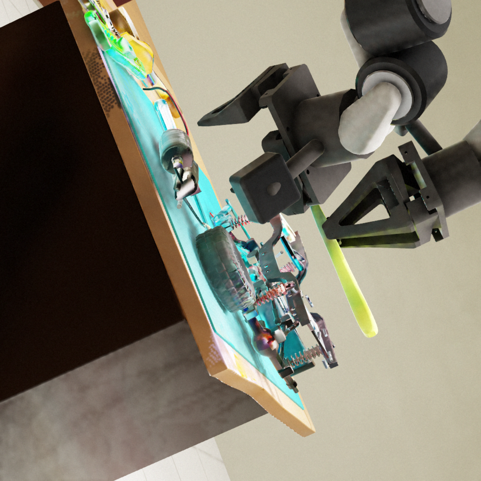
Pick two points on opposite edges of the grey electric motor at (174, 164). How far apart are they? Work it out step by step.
Physical span ≈ 2.8 cm
Edge pixels: (163, 168), (193, 158)
Span in pixels = √((193 − 163)² + (168 − 158)²) = 32 px
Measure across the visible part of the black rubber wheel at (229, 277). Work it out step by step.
Physical span ≈ 7.5 cm
Edge pixels: (207, 230), (243, 308)
Span in pixels = √((243 − 207)² + (308 − 230)²) = 86 px
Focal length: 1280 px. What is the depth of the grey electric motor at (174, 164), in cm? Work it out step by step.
Distance = focal length × physical span / span in pixels = 1280 × 2.8 / 32 = 112.0 cm
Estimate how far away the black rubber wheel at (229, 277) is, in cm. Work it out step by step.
Distance = focal length × physical span / span in pixels = 1280 × 7.5 / 86 = 111.6 cm
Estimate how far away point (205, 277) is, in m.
1.089
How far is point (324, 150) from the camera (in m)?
1.014
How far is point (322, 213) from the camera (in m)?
1.139
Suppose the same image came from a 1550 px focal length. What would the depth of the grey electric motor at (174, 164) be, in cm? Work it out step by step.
Distance = focal length × physical span / span in pixels = 1550 × 2.8 / 32 = 135.6 cm
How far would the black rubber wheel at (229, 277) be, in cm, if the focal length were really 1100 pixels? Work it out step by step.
Distance = focal length × physical span / span in pixels = 1100 × 7.5 / 86 = 95.9 cm
